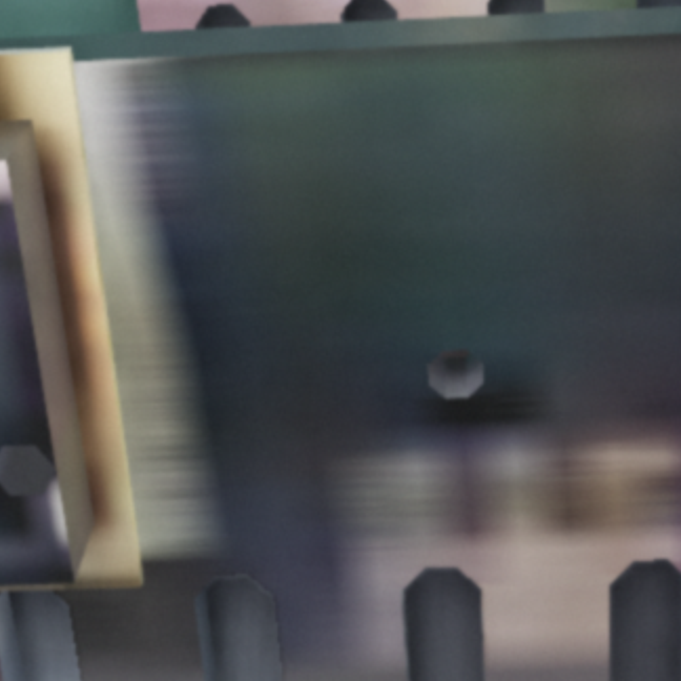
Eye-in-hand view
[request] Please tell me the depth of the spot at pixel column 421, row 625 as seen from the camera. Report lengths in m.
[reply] 0.087
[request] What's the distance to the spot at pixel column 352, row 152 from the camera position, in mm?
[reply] 71
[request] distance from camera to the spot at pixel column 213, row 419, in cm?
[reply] 7.8
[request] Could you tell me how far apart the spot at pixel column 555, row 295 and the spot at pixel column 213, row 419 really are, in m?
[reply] 0.017
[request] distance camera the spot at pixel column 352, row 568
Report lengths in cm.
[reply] 8.2
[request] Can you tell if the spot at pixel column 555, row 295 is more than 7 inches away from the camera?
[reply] No
